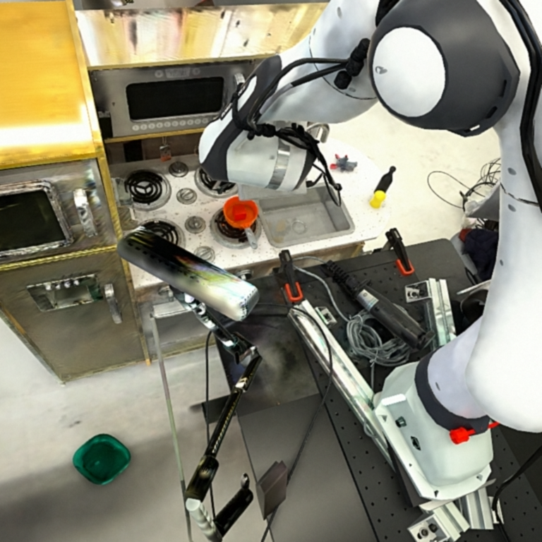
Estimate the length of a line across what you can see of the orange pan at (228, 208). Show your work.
Physical span ≈ 7.2 cm
Edges: (238, 227), (258, 209)
Span in pixels = √((258 − 238)² + (227 − 209)²) = 27 px
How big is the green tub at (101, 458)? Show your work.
Physical span ≈ 13.7 cm
Edges: (85, 442), (118, 474)
Span in pixels = √((118 − 85)² + (474 − 442)²) = 46 px
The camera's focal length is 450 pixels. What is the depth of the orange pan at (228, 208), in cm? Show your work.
Depth = focal length × physical span / span in pixels = 450 × 7.2 / 27 = 120.0 cm
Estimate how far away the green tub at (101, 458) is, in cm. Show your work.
Depth = focal length × physical span / span in pixels = 450 × 13.7 / 46 = 134.0 cm
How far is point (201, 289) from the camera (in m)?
0.50
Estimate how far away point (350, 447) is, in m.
0.78
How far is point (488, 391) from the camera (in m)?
0.45
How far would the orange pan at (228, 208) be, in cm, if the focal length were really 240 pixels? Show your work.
Depth = focal length × physical span / span in pixels = 240 × 7.2 / 27 = 64.0 cm
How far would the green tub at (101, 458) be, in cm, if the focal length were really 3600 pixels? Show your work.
Depth = focal length × physical span / span in pixels = 3600 × 13.7 / 46 = 1072.2 cm
